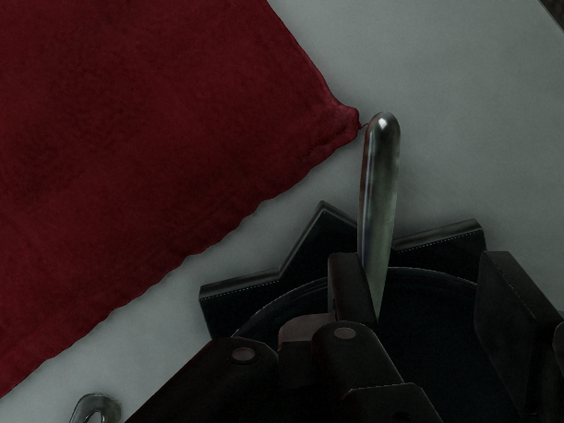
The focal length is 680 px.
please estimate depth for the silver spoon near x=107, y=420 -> 10 inches
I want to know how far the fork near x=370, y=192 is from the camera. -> 7 inches
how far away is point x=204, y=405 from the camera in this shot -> 4 inches
